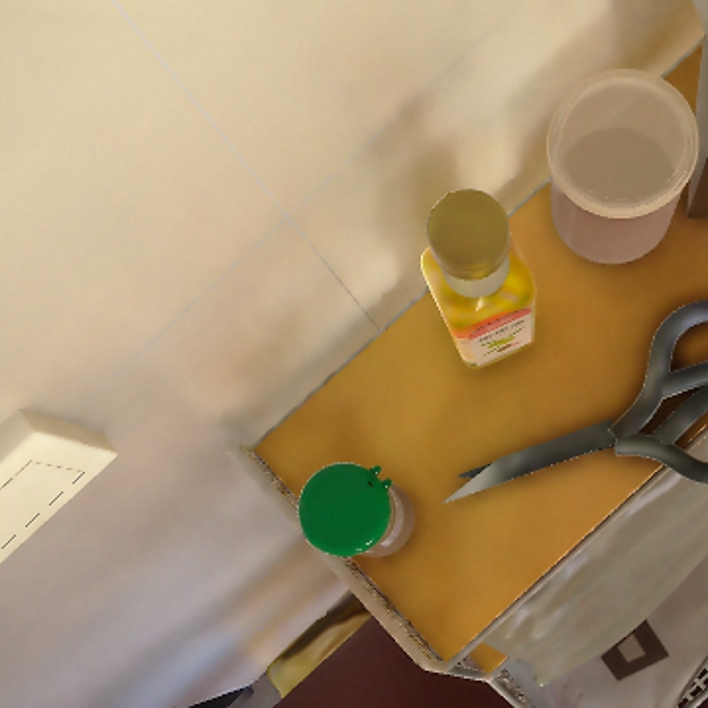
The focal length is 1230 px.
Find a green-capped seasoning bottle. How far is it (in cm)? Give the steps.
Location: (351, 520)
Edges: (297, 506), (391, 511)
Apparent size = √((391 − 297)² + (511 − 506)²) = 94 px
Actual size ≈ 4.2 cm
Distance = focal length × actual size ÷ apparent size = 1230 × 4.2 ÷ 94 = 55.0 cm
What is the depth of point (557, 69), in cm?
58.9
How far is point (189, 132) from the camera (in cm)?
38.2
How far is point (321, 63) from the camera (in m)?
0.41
